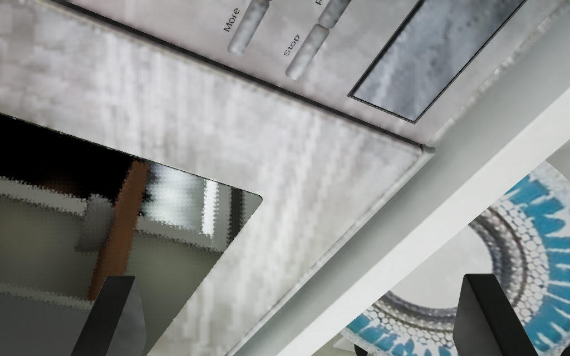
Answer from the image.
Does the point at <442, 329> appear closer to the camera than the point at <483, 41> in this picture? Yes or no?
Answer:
No.
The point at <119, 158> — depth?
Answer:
8.4 inches.
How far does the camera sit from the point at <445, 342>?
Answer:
31.8 inches.
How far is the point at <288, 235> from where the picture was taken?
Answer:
9.9 inches.
